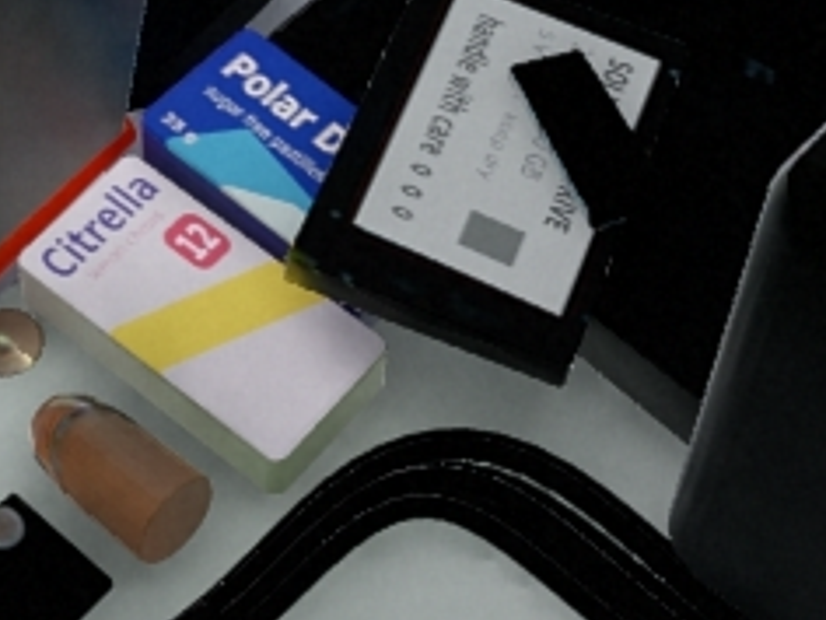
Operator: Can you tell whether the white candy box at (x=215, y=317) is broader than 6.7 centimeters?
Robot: nope
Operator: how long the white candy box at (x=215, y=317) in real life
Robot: ~8.8 centimeters
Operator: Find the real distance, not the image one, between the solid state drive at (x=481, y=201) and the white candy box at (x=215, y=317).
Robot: ~7.1 centimeters
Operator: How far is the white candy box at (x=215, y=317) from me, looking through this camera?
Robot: ~55.4 centimeters
